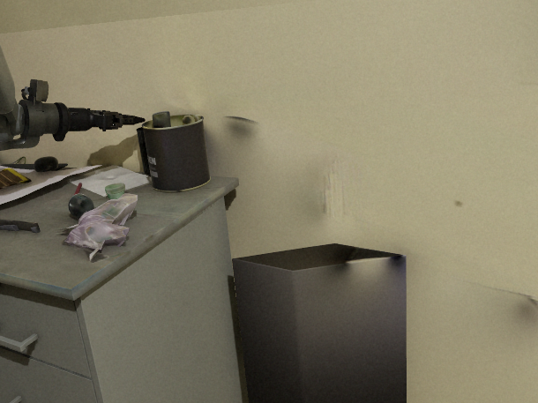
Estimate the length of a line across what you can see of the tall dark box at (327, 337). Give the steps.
True size ≈ 33.4 cm
Opposite edges: (240, 337), (406, 337)
Size in pixels = 406 - 240 = 166 px
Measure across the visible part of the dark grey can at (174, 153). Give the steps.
True size ≈ 12.2 cm
Opposite edges: (148, 157), (206, 150)
Size in pixels = √((206 - 148)² + (157 - 150)²) = 58 px
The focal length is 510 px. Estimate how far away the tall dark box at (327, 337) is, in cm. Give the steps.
Distance from the camera = focal length · true size / size in pixels = 510 · 33.4 / 166 = 102.6 cm
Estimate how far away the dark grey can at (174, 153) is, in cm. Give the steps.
Distance from the camera = focal length · true size / size in pixels = 510 · 12.2 / 58 = 107.3 cm
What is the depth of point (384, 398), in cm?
105.6
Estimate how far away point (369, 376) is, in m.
1.036
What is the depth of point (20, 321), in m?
0.845
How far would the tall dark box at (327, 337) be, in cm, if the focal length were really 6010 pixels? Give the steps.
Distance from the camera = focal length · true size / size in pixels = 6010 · 33.4 / 166 = 1209.2 cm
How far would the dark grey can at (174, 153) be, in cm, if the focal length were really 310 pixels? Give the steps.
Distance from the camera = focal length · true size / size in pixels = 310 · 12.2 / 58 = 65.2 cm
